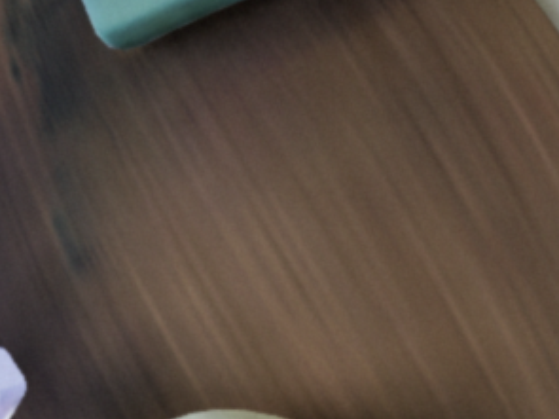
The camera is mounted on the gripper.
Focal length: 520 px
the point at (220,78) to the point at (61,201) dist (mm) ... 51
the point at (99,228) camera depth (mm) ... 126
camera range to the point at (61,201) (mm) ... 128
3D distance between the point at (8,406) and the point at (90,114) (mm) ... 74
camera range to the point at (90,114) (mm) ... 130
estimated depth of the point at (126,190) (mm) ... 126
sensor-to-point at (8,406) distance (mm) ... 96
